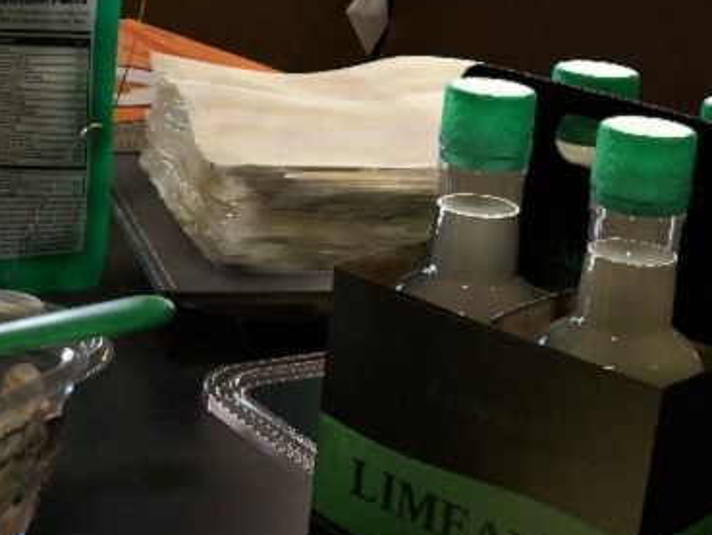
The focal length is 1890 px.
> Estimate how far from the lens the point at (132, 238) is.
795 millimeters.
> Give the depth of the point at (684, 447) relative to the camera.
488 millimeters.
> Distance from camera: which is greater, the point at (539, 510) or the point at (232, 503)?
The point at (232, 503).
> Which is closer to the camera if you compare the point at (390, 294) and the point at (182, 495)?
The point at (390, 294).
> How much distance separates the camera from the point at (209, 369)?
764 millimeters.
